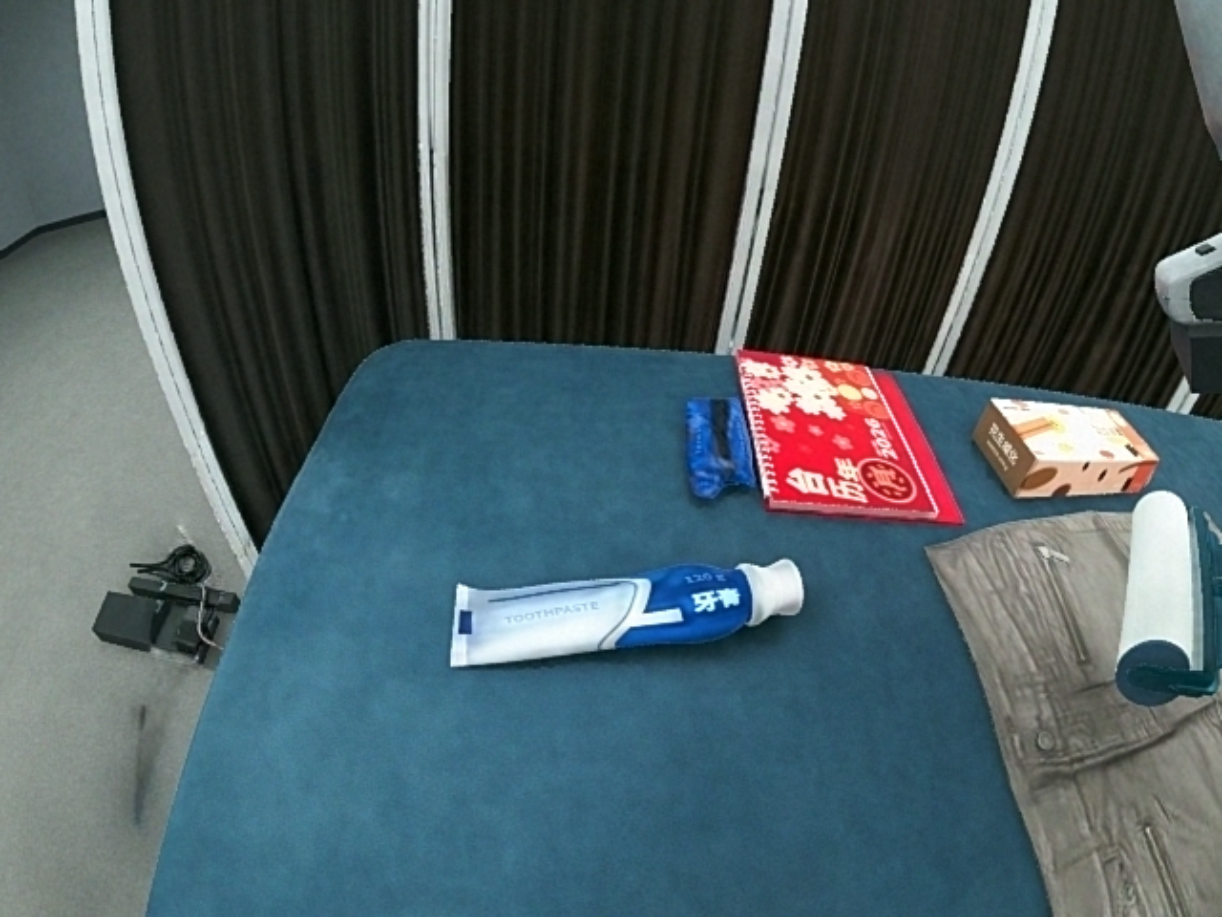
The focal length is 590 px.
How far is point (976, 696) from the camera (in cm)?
29.4
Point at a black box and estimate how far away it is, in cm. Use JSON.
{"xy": [126, 625], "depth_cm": 94.5}
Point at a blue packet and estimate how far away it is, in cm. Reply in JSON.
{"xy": [713, 469], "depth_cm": 41.4}
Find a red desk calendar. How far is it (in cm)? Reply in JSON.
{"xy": [844, 440], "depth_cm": 46.2}
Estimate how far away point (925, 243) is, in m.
1.02
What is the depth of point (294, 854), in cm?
20.6
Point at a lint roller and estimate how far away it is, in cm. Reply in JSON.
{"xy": [1177, 604], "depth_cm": 19.3}
